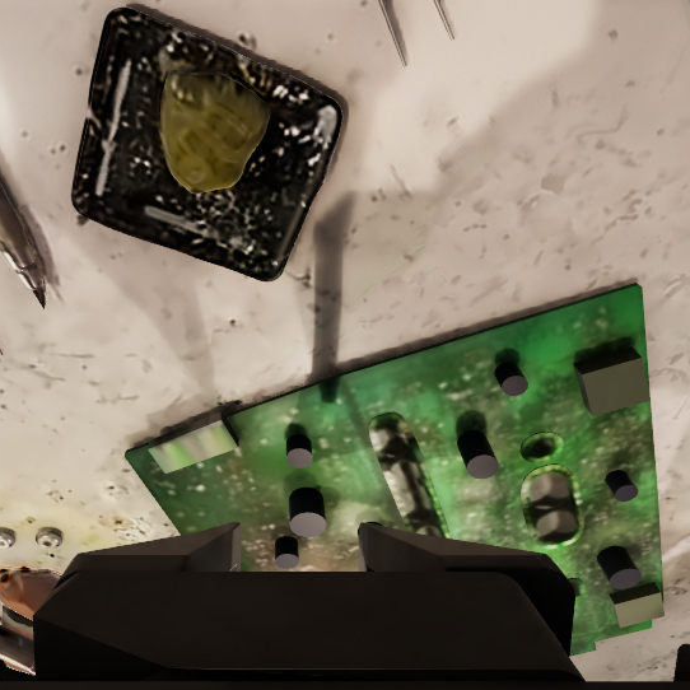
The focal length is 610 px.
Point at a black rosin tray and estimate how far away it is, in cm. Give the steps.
Location: (187, 149)
Endpoints: (86, 104), (315, 196)
Apparent span = sqrt((315 - 86)**2 + (196 - 104)**2) = 247 px
Actual span ~ 5.7 cm
Distance = focal length * actual span / apparent span = 610 * 5.7 / 247 = 14.1 cm
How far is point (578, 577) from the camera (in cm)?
23.6
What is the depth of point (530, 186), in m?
0.155
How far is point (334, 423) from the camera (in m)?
0.192
